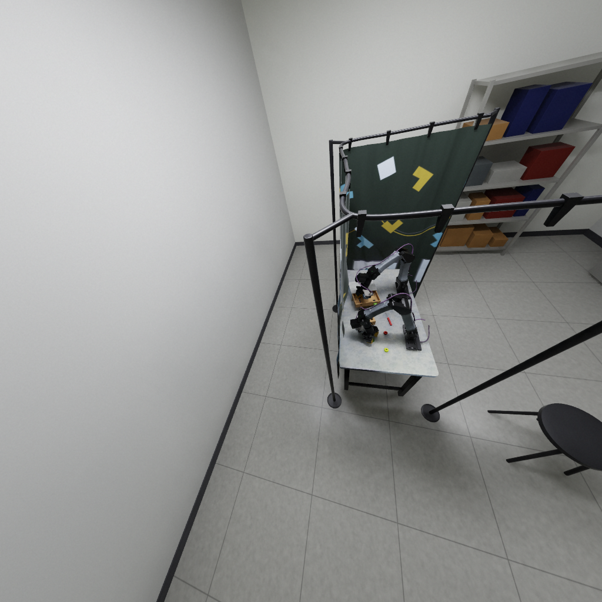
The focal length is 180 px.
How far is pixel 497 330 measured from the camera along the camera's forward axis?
1.95 metres

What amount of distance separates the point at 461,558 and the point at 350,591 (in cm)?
71.4

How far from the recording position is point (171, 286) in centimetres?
117.3

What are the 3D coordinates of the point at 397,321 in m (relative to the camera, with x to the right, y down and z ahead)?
(0.747, 0.162, 1.405)

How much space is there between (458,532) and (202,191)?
294.3 centimetres

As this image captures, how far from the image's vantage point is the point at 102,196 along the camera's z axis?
83.2 centimetres

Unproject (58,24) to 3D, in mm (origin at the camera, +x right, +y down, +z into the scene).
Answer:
(-927, -1055, 691)

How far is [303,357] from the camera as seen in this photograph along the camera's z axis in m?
2.13

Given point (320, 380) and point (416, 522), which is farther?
point (320, 380)

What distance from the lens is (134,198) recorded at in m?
0.95

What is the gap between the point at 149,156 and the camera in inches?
39.82

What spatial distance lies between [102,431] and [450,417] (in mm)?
2364

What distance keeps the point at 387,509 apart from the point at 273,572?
865 mm

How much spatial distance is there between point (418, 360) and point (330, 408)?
3.213 feet

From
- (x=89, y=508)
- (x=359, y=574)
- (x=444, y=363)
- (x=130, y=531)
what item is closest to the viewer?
(x=89, y=508)

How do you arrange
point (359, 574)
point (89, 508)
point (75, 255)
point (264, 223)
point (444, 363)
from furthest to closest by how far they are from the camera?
point (264, 223) > point (444, 363) > point (359, 574) > point (89, 508) > point (75, 255)

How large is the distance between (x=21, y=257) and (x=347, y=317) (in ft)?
5.42

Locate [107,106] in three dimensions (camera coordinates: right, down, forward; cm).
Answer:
(-89.4, -90.0, 83.7)

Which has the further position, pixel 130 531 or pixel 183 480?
pixel 183 480

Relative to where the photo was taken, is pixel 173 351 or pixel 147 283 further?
pixel 173 351

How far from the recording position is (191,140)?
126.5 cm

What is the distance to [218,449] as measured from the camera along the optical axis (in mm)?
1660

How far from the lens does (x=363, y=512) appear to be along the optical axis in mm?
1299
